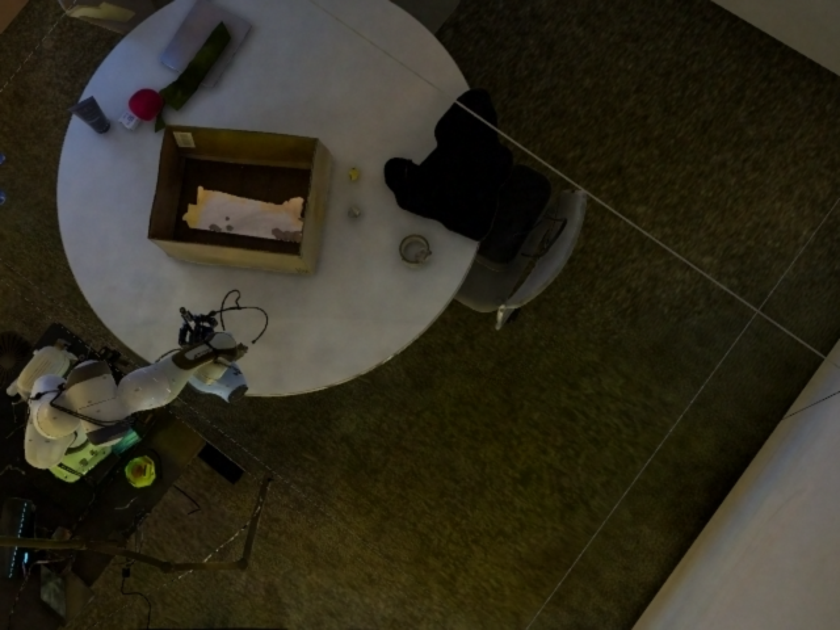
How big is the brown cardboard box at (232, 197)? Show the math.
Physical size ≈ 50.4 cm
Endpoints: (156, 188), (324, 209)
Apparent size = √((324 - 156)² + (209 - 188)²) = 169 px
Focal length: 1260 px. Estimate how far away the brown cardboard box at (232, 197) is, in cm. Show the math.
Depth = focal length · physical size / apparent size = 1260 · 50.4 / 169 = 375.8 cm
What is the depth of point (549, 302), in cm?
456.7
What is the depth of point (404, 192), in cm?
386.4
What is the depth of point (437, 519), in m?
4.453
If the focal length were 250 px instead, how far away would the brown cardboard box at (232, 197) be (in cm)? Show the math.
Depth = focal length · physical size / apparent size = 250 · 50.4 / 169 = 74.6 cm
